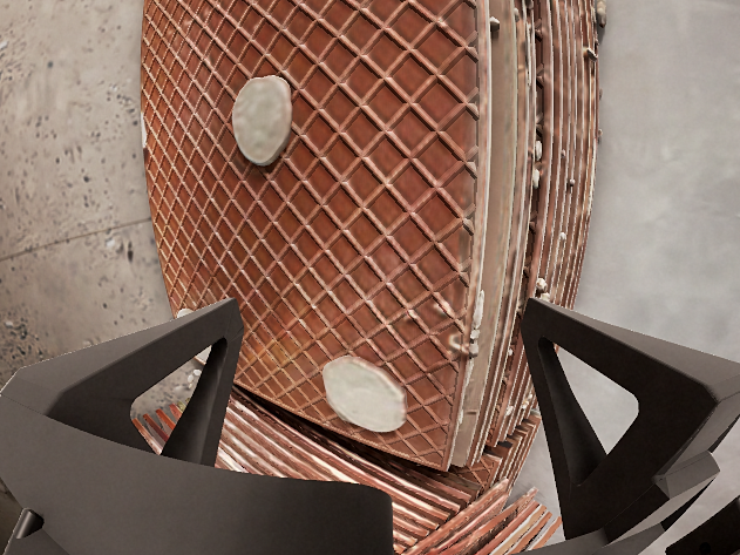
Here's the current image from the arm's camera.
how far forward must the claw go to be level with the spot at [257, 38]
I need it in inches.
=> 3.4 inches
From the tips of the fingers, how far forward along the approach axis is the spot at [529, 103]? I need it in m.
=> 0.045 metres
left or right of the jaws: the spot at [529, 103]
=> Right
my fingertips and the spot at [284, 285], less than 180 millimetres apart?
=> Yep
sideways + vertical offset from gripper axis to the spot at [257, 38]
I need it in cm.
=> 6.2 centimetres left, then 10.1 centimetres up
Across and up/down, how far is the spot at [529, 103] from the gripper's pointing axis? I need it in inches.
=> 2.3 inches right, then 2.7 inches up
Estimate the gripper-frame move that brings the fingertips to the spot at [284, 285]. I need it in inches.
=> 2.0 inches left, then 1.1 inches down, then 2.5 inches forward
